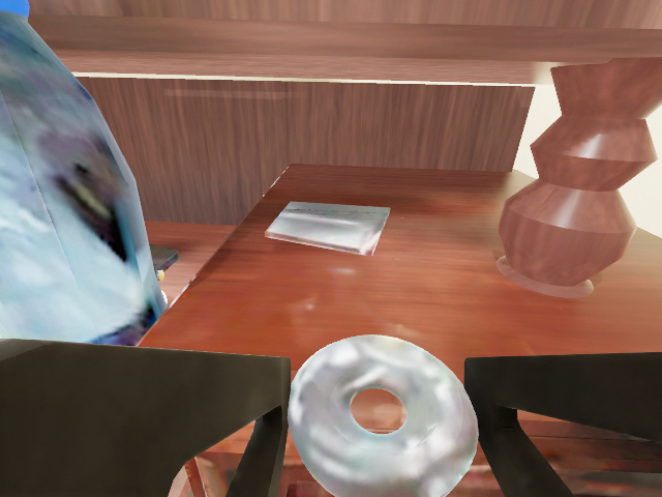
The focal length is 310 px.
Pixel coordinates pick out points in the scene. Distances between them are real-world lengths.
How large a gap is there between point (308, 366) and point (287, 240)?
14.0 centimetres

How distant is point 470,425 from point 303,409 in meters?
0.04

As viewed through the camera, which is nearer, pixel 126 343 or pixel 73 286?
pixel 73 286

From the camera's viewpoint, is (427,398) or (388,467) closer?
(388,467)

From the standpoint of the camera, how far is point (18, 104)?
0.10 meters

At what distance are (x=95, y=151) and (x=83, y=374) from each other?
132mm

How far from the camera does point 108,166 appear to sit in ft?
0.40

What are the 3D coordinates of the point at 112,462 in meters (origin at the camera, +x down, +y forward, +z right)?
(0.013, 0.020, -0.014)

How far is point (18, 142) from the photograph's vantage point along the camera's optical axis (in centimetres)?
9.9

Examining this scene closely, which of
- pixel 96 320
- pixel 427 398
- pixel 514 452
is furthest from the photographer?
pixel 96 320

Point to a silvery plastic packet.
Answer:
(369,224)

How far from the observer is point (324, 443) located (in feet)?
0.22

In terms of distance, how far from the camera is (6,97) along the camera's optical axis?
0.10 meters

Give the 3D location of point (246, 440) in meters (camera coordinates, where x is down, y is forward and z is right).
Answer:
(0.083, 0.135, -0.036)

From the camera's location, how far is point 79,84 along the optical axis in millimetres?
118

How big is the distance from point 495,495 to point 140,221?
0.655 ft

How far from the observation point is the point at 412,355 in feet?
0.30

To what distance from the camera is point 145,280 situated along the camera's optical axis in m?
0.15
